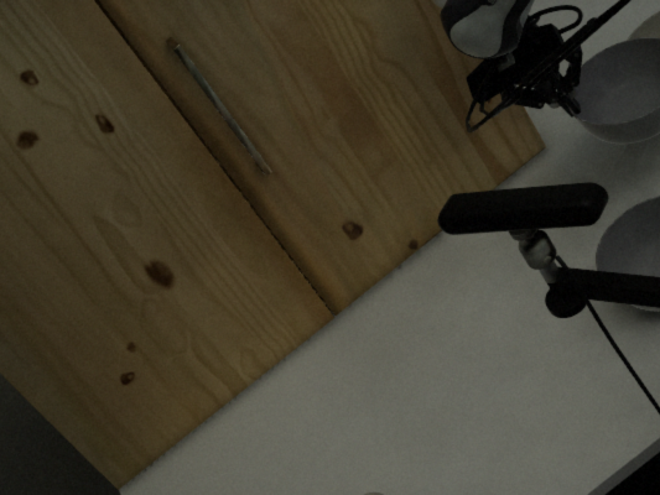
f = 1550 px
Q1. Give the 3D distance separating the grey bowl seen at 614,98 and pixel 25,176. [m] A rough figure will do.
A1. Just about 0.8 meters.

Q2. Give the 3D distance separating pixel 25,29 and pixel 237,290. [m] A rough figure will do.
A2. Just about 0.5 meters.

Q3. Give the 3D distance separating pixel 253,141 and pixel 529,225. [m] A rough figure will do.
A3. Just about 0.7 meters.

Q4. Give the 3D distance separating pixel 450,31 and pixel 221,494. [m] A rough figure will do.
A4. Just about 0.7 meters.

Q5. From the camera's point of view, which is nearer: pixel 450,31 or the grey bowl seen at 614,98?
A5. Pixel 450,31 is closest.

